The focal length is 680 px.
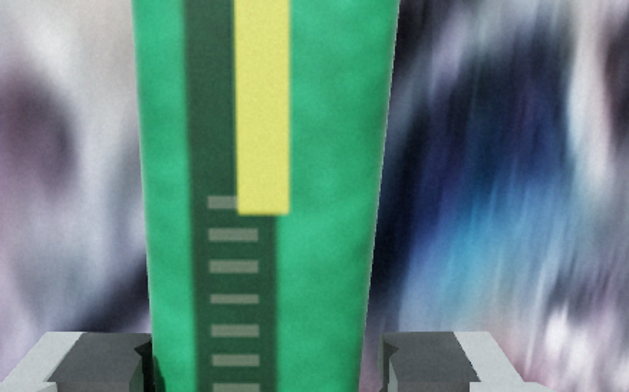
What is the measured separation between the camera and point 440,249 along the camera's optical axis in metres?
0.12

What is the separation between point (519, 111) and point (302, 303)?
58 mm

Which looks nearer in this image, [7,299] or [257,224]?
[257,224]

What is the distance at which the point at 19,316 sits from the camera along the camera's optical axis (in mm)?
120

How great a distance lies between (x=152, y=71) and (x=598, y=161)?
8.0 centimetres

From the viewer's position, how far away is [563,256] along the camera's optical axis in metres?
0.12

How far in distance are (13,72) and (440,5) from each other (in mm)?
72

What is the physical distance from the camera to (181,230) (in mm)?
80

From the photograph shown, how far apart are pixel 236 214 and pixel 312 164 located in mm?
11

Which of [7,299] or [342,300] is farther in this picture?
[7,299]

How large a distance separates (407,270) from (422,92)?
0.03 metres

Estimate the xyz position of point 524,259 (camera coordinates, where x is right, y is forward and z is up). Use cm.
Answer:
(3.7, 12.2, -1.1)

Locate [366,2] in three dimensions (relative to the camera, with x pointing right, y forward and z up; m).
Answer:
(0.006, 0.075, 0.021)

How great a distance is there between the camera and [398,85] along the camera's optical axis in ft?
0.38

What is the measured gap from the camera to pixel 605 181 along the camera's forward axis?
12.0 cm

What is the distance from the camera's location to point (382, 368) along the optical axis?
90 millimetres

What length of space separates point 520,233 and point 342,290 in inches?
2.02

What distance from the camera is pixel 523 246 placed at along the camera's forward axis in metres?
0.12

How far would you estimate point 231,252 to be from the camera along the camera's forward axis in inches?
3.15

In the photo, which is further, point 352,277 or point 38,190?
point 38,190

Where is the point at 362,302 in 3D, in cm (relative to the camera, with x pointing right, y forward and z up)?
(0.6, 8.5, -1.3)
